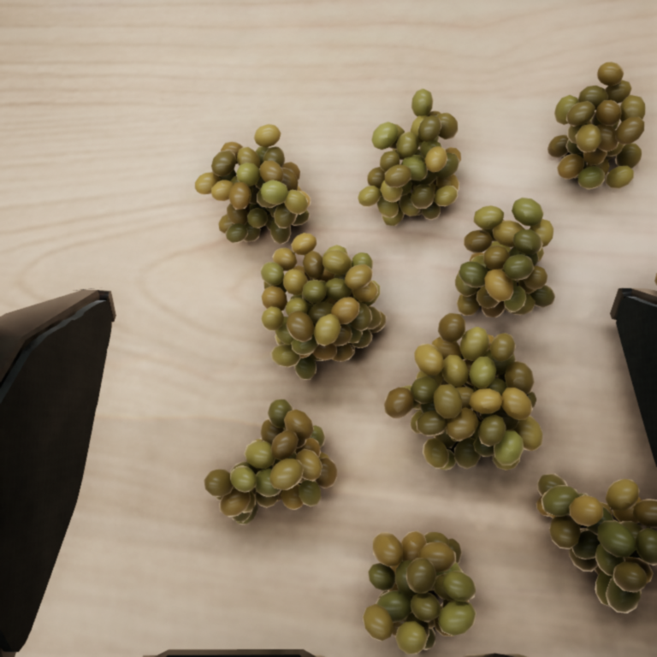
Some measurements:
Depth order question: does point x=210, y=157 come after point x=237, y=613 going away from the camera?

yes

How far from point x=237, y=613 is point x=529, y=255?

around 7.6 cm

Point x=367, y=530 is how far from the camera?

around 11.1 cm

